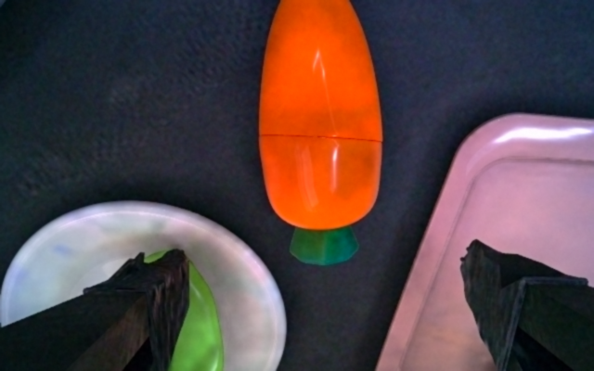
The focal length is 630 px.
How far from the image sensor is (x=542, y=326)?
0.112 m

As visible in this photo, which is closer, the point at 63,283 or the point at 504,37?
the point at 504,37

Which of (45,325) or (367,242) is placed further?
(367,242)

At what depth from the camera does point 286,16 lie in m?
0.166

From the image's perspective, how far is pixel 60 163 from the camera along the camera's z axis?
20.5 cm

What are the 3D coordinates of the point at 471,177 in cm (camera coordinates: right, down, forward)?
(5.4, -0.2, 19.6)

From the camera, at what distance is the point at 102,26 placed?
0.187m

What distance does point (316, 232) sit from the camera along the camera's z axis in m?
0.189

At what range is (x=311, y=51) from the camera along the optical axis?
163 mm

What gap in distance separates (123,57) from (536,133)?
0.418 ft

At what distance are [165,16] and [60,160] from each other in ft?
0.197

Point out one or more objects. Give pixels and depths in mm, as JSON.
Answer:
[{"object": "carrot", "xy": [336, 103], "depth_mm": 165}]

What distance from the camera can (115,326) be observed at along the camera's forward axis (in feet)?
0.336

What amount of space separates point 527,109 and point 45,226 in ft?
0.527

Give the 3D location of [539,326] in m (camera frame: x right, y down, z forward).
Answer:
(0.044, 0.025, 0.113)

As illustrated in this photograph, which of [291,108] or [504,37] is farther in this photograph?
[504,37]

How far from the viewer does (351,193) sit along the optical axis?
17.6 cm

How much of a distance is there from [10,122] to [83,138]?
0.075 ft
